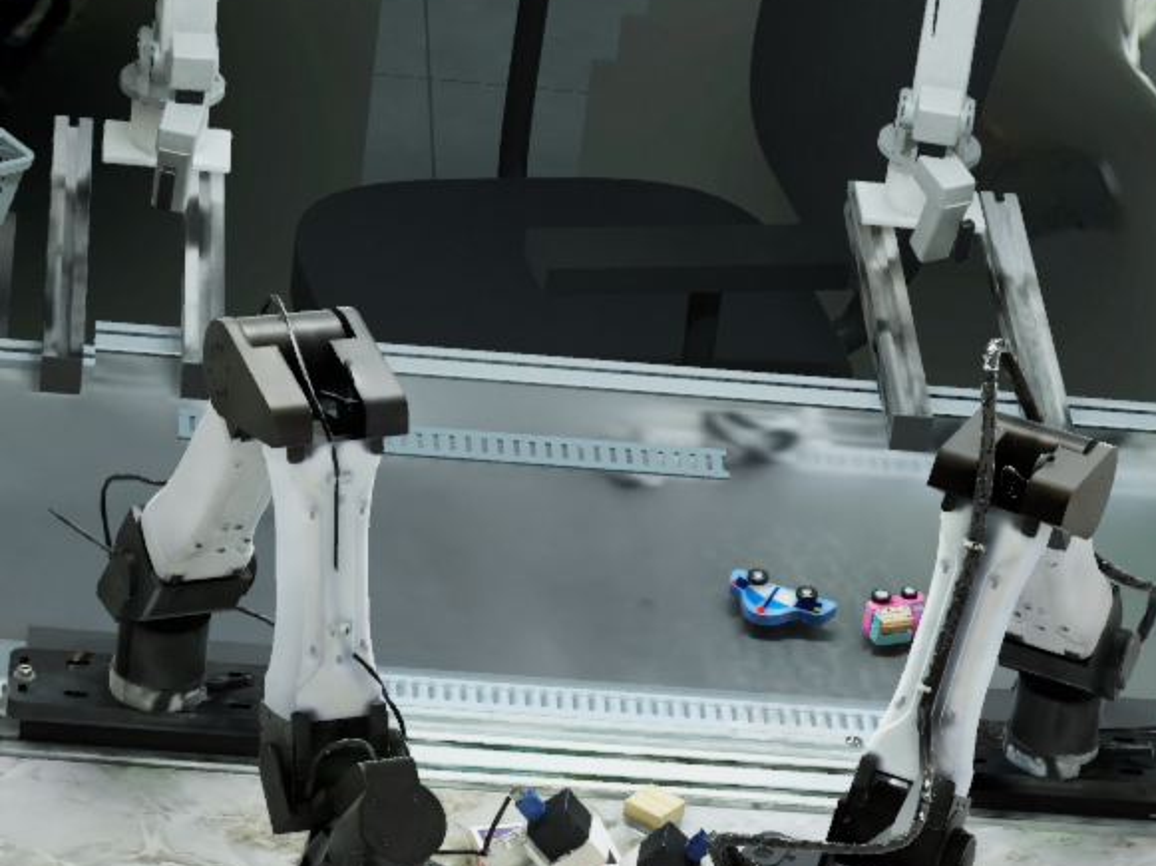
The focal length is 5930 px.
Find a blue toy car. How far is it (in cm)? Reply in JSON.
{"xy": [774, 612], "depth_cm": 420.8}
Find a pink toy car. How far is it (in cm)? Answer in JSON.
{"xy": [904, 616], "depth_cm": 421.2}
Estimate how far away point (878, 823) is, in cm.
368.2
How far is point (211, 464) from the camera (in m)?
3.785
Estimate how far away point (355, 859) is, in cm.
360.8
